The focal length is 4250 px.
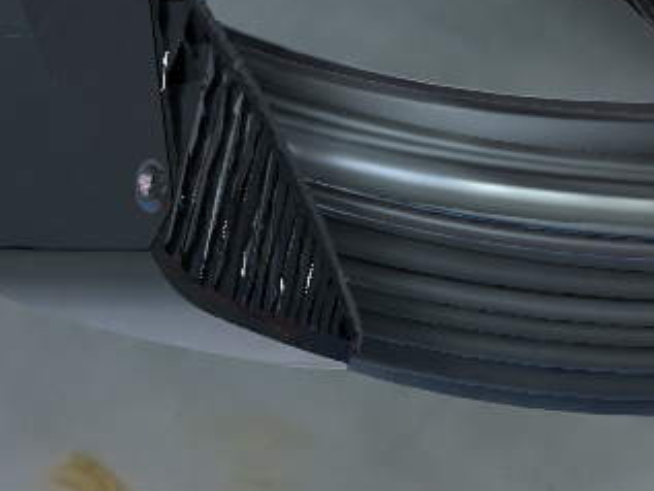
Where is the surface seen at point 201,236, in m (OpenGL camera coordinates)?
(-0.014, 0.001, -0.456)

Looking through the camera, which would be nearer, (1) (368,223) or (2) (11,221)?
(2) (11,221)

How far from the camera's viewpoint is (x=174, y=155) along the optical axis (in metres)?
0.450

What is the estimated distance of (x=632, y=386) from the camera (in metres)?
0.572

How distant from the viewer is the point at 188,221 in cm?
45.3

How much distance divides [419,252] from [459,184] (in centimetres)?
1.3

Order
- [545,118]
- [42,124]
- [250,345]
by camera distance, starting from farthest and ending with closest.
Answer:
[545,118], [250,345], [42,124]

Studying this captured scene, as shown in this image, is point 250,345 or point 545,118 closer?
point 250,345

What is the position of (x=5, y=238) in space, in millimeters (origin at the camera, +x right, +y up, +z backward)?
(-35, 1, -456)

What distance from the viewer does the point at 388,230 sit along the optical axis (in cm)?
55.6

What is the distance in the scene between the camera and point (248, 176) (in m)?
0.464

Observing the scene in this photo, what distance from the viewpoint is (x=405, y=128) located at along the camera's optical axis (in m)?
0.551

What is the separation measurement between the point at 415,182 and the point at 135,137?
109mm

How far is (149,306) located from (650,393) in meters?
0.131

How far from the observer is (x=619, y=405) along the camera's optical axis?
578 mm

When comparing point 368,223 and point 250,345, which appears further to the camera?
point 368,223

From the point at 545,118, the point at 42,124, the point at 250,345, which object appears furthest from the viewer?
the point at 545,118

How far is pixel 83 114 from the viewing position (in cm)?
43.7

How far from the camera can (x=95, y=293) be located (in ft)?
1.506

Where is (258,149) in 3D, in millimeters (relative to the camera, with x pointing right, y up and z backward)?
(-7, 10, -465)

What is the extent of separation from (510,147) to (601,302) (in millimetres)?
25

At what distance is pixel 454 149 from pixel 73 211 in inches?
4.40
